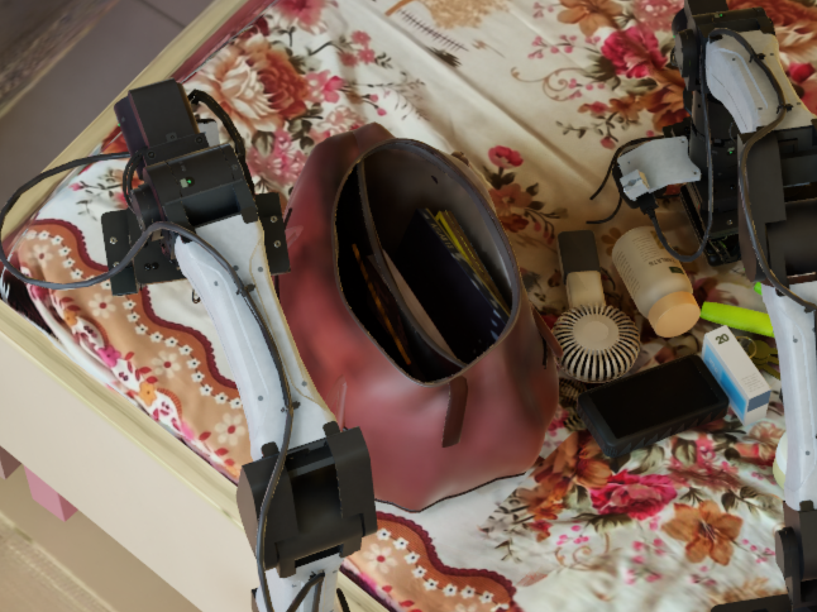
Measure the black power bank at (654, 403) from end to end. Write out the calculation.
Actual size ≈ 13.4 cm
Opposite edges: (588, 428), (716, 381)
Apparent size = sqrt((716 - 588)^2 + (428 - 381)^2) = 136 px
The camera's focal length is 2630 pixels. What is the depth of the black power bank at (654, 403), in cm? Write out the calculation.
Depth = focal length * actual size / apparent size = 2630 * 13.4 / 136 = 259.1 cm
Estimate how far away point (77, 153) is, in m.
2.636
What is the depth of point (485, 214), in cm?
234.7
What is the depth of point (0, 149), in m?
3.162
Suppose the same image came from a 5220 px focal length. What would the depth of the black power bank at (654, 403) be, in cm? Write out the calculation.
Depth = focal length * actual size / apparent size = 5220 * 13.4 / 136 = 514.3 cm
